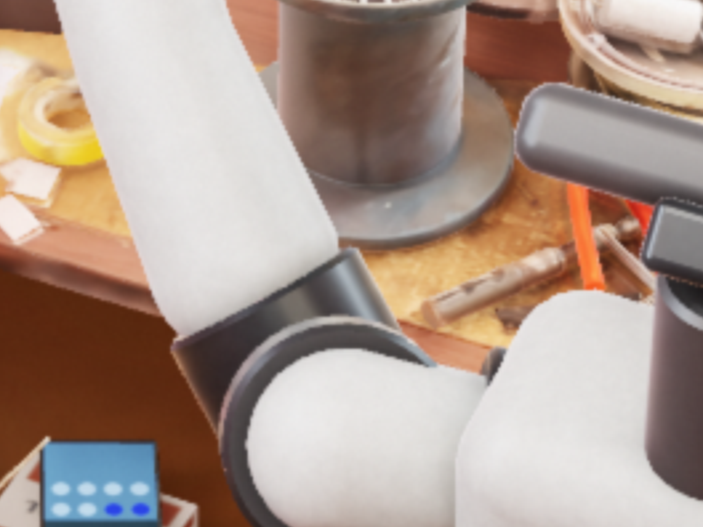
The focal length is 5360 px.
<question>distance from camera to point (589, 504)? (Unit: feet) Leave out the unit.</question>
<answer>6.6</answer>
<question>Tell me whether point (390, 184) is closer to the camera than point (531, 448). Answer yes or no.</question>
<answer>No</answer>
<question>Compute the depth of point (307, 94) in camera coordinates. (Unit: feet) Leave out the unit.</question>
<answer>9.2</answer>
<question>Depth reading at point (462, 432)? (Unit: feet) Leave out the unit.</question>
<answer>6.8</answer>
<question>I'm wondering how far point (430, 57) is from point (531, 448). (Unit: feet) Leave out the unit.</question>
<answer>2.6</answer>
